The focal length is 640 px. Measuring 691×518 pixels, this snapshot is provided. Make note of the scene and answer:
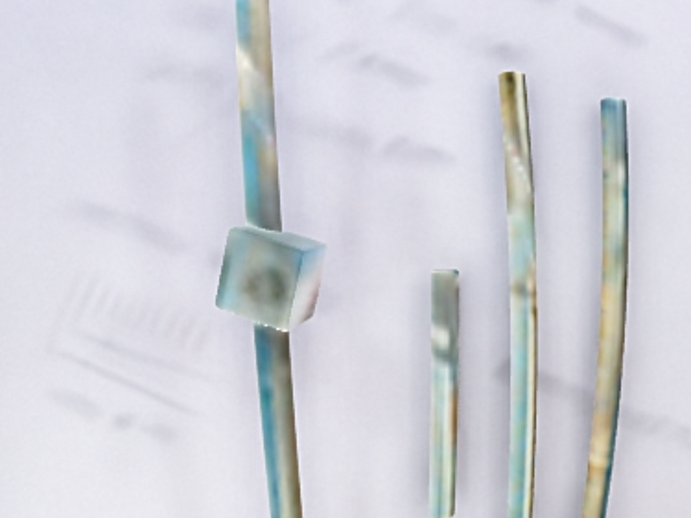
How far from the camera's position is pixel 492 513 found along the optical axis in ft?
0.385

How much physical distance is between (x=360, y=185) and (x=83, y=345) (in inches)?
2.34

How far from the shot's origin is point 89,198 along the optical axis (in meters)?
0.111

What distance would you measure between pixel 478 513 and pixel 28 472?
0.091 m

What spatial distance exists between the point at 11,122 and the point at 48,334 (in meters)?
0.042

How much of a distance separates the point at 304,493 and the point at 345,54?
82 millimetres

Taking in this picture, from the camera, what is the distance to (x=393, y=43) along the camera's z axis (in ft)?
0.368

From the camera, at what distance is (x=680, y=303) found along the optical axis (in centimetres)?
11.7

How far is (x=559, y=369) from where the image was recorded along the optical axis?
0.117 metres

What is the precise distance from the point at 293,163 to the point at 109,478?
0.070m

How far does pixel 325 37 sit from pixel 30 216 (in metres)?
0.064

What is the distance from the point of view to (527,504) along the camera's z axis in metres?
0.112

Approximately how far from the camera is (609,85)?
11.4 centimetres

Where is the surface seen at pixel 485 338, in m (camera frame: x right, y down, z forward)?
(0.026, 0.014, 0.116)

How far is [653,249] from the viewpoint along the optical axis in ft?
0.382

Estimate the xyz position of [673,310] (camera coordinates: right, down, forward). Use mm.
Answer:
(66, 10, 117)

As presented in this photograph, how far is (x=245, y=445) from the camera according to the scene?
0.114 m

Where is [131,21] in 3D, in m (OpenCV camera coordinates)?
(-0.040, -0.045, 0.110)
